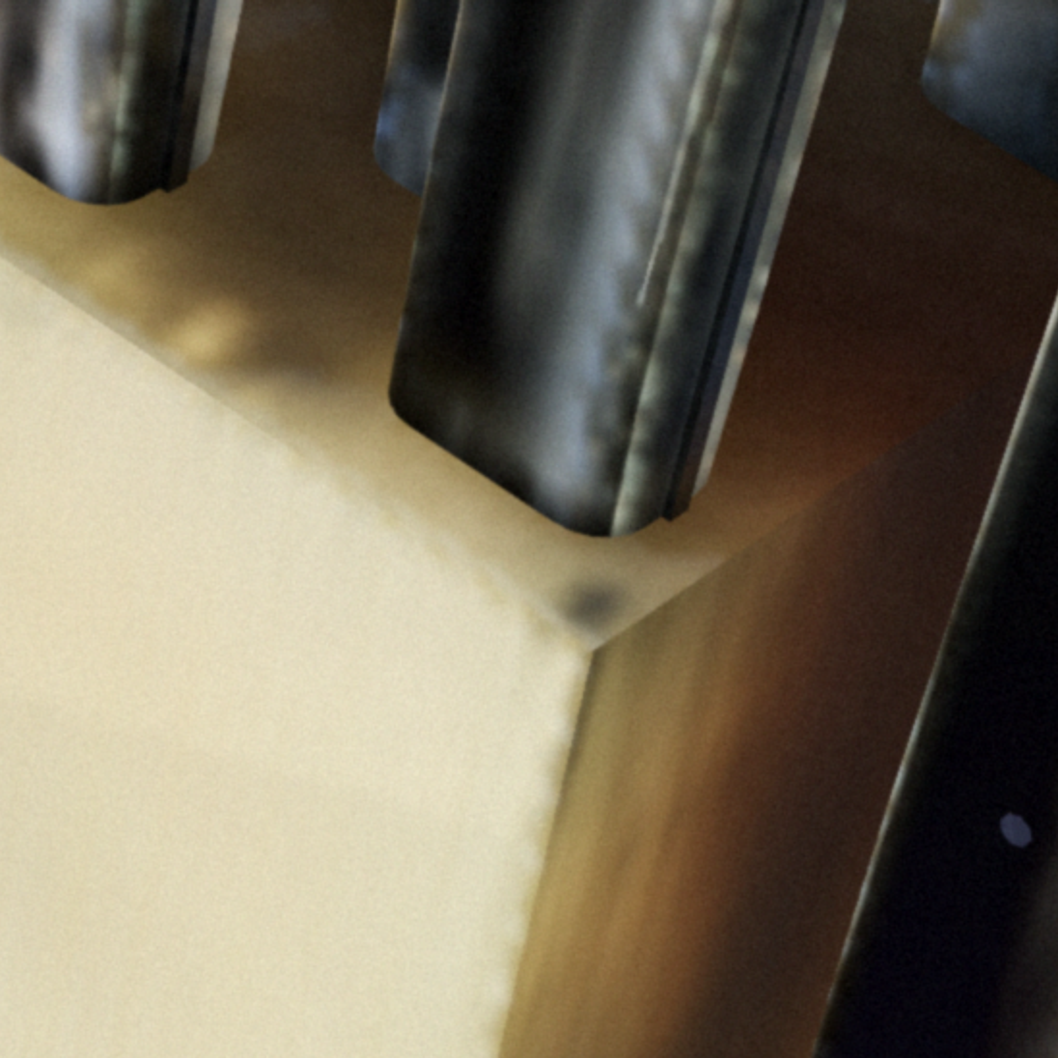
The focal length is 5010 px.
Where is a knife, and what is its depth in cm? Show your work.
Location: (574, 406)
Endpoints: (425, 184), (766, 282)
Size in pixels = √((766 - 425)² + (282 - 184)²) = 355 px
True size ≈ 1.8 cm
Depth = focal length × true size / size in pixels = 5010 × 1.8 / 355 = 25.4 cm
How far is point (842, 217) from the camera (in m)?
0.294
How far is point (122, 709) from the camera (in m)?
0.286
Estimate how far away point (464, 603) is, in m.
0.265
